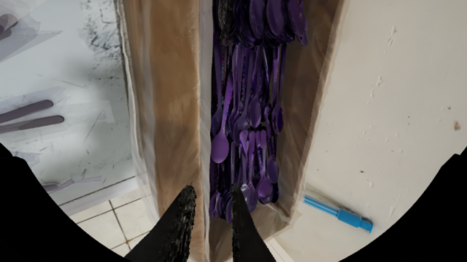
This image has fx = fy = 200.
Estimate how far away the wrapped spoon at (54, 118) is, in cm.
26.7
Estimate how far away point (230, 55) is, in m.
0.33
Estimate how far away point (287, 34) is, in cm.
28.6
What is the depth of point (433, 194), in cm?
1.2
